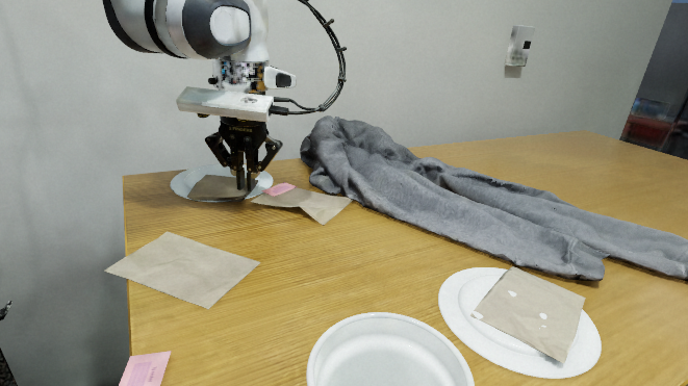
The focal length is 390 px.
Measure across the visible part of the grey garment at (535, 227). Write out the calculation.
True span ~ 71.4 cm
Edge pixels: (301, 143), (679, 279)
Span in the image = sqrt((679 - 301)**2 + (279 - 143)**2) = 402 px
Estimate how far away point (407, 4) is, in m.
1.07
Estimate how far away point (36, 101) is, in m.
0.77
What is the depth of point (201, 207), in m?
0.66
